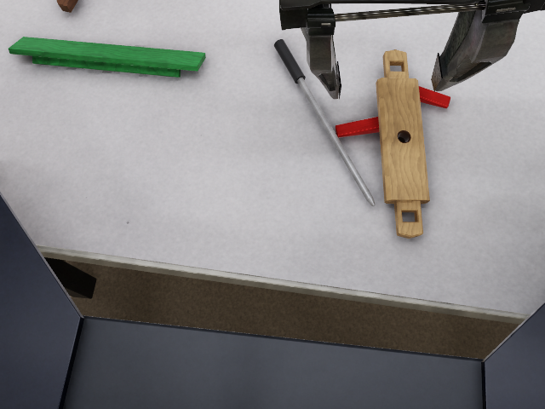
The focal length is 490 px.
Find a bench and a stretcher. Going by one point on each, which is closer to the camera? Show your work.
Bench: at (42, 46), depth ≈ 48.2 cm
Stretcher: at (407, 176), depth ≈ 40.4 cm
Depths: 40.4 < 48.2
Answer: stretcher
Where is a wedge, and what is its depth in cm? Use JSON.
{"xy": [348, 129], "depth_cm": 43.4}
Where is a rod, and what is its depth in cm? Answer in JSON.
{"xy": [298, 78], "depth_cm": 45.3}
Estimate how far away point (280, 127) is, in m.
0.447
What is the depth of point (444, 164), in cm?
42.3
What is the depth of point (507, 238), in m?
0.396
